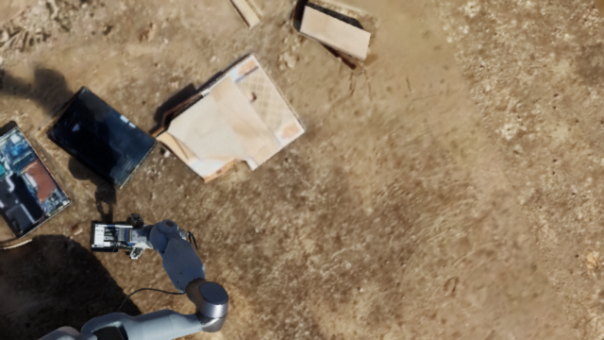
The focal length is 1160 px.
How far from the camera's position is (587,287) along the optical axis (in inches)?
156.57

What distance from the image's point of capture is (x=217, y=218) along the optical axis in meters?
3.893

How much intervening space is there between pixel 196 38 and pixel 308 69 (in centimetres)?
39.3

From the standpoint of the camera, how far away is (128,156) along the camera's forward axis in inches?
152.83

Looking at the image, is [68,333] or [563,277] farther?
[563,277]

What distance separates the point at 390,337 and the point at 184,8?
1317 mm

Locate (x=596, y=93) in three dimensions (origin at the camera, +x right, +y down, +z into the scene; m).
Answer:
(1.028, -0.265, 4.028)

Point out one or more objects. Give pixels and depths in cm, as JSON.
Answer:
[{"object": "cream patterned sheet", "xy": [291, 129], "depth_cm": 393.0}, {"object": "cardboard sheet", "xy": [183, 154], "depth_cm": 389.5}, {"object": "dark laptop cover", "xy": [105, 129], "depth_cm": 388.2}, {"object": "brown strip", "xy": [352, 65], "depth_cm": 395.7}, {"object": "beige cardboard panel", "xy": [231, 92], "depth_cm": 392.0}, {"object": "beige rectangular block", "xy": [356, 38], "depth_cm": 393.4}]

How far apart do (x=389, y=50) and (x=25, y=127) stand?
125.8 centimetres

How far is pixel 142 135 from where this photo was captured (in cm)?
389.0

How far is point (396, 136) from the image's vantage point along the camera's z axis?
3961 mm

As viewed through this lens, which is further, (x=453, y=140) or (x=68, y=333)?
(x=453, y=140)

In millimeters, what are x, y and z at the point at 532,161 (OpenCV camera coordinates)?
(797, -31, 3993)

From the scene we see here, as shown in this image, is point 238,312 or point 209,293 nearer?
point 209,293

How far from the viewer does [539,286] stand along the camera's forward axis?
3.964m

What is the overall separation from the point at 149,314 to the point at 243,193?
81.7 centimetres

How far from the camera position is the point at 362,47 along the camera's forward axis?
154.83 inches

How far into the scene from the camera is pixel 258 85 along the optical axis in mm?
3932
